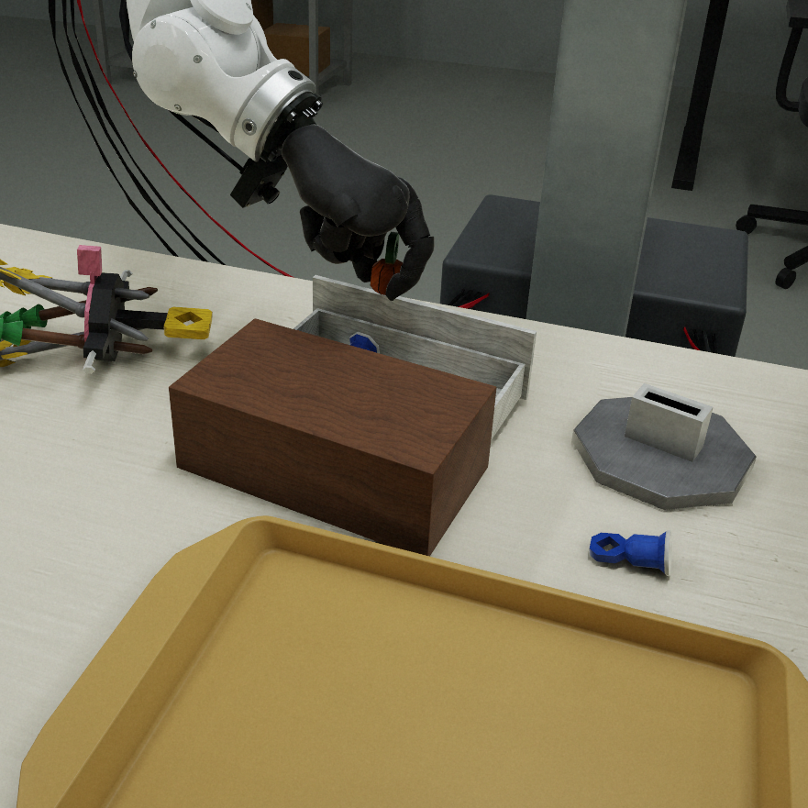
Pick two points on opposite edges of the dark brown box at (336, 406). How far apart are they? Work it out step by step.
Physical size ≈ 24.4 cm
Edge pixels: (190, 369), (490, 445)
Apparent size = √((490 - 190)² + (445 - 369)²) = 309 px
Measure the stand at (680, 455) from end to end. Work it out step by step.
Physical size ≈ 13.7 cm
Edge pixels: (585, 416), (744, 481)
Apparent size = √((744 - 585)² + (481 - 416)²) = 172 px
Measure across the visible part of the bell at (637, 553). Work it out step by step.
Physical size ≈ 5.7 cm
Edge pixels: (589, 553), (671, 553)
Apparent size = 671 - 589 = 82 px
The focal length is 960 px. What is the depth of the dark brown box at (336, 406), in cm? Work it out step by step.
Depth = focal length · physical size / apparent size = 960 · 24.4 / 309 = 75.8 cm
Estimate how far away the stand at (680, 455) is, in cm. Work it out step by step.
Depth = focal length · physical size / apparent size = 960 · 13.7 / 172 = 76.5 cm
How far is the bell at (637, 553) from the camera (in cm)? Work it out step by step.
Depth = focal length · physical size / apparent size = 960 · 5.7 / 82 = 66.7 cm
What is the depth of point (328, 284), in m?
0.908
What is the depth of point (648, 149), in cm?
104.8
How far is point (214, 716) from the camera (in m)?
0.575
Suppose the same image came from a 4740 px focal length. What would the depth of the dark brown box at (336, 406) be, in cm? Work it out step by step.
Depth = focal length · physical size / apparent size = 4740 · 24.4 / 309 = 374.3 cm
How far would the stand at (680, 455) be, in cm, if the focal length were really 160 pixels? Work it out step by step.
Depth = focal length · physical size / apparent size = 160 · 13.7 / 172 = 12.7 cm
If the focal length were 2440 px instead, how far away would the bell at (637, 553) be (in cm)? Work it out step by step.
Depth = focal length · physical size / apparent size = 2440 · 5.7 / 82 = 169.6 cm
